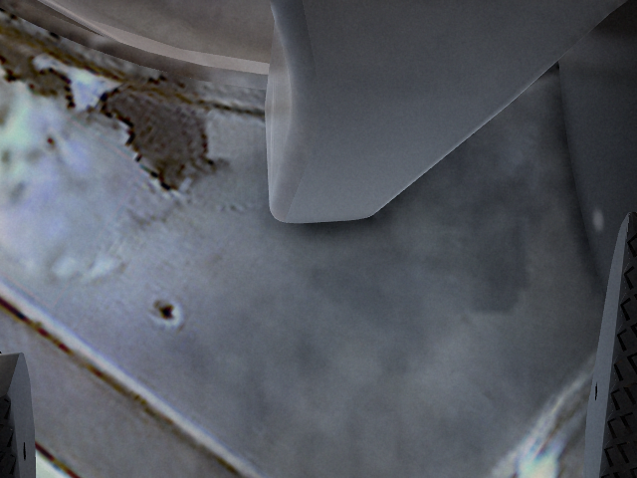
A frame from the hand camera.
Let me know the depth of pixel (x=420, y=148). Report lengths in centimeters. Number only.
8.8
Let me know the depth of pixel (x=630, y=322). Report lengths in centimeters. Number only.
6.1
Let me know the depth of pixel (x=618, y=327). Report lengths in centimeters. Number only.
6.3
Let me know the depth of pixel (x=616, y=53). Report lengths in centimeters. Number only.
10.7
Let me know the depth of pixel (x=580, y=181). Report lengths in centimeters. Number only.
13.3
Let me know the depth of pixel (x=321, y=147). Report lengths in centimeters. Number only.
8.5
